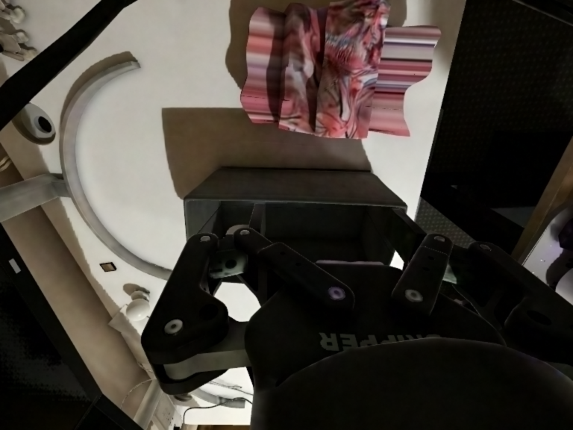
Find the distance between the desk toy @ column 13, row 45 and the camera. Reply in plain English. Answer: 29.6cm or so.
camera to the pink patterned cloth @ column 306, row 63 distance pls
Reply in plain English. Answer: Somewhere near 23.6cm.
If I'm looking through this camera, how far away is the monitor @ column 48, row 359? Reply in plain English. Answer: Somewhere near 30.1cm.
